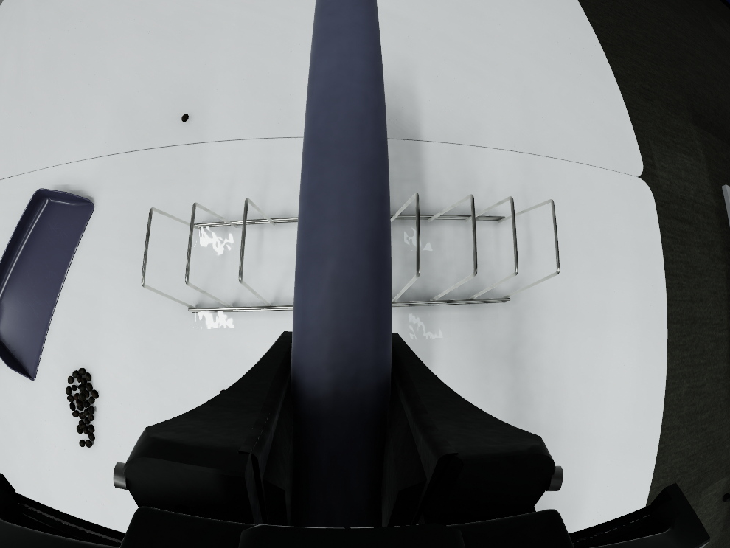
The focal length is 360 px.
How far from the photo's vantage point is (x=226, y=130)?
0.34 m

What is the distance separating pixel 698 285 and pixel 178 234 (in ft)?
6.57

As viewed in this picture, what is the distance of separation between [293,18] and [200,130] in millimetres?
192

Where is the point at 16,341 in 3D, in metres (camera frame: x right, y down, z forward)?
(-0.408, 0.074, 0.281)

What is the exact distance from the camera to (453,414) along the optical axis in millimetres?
69

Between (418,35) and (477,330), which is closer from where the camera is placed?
(477,330)

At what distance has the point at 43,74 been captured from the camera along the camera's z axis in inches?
13.24

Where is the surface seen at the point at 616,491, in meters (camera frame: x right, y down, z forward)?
(0.323, 0.261, 0.322)

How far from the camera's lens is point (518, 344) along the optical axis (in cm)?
33.5

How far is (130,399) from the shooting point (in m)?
0.29

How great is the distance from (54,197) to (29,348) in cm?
18.1

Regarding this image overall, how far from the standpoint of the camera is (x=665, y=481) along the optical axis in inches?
42.52

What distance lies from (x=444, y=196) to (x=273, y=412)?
316 mm

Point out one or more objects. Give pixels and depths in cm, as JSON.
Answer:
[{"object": "silver wire rack", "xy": [392, 217], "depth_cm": 32.4}, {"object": "grey purple dustpan", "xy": [16, 288], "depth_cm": 28.9}, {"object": "grey purple brush", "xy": [334, 187], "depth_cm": 9.3}]

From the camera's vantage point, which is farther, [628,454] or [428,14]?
[428,14]

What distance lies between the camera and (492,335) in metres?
0.33

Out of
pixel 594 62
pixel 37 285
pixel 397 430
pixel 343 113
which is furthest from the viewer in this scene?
pixel 594 62

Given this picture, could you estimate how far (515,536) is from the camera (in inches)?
1.00
